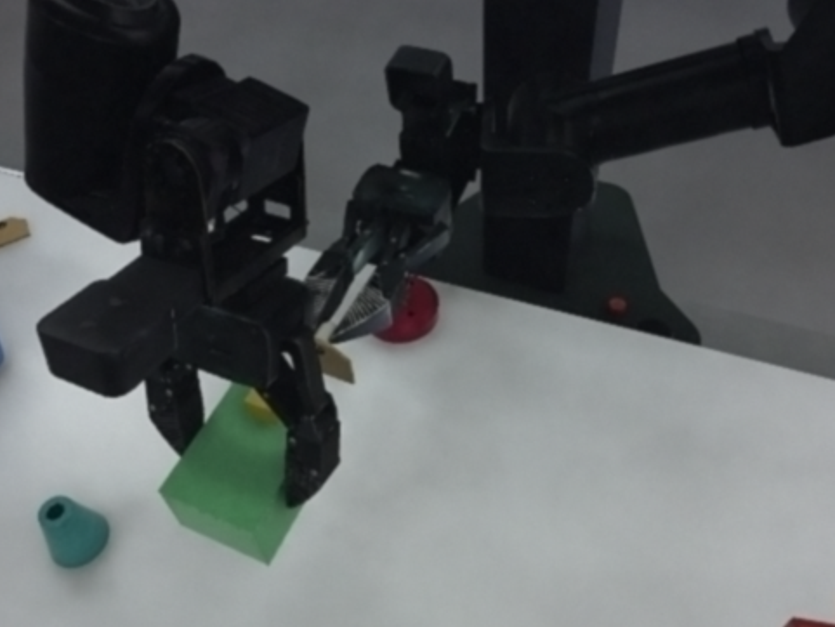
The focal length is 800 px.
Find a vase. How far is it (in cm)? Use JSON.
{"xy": [82, 539], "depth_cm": 62.9}
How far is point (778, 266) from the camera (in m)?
1.787
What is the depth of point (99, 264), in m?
0.863
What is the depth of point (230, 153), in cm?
40.0
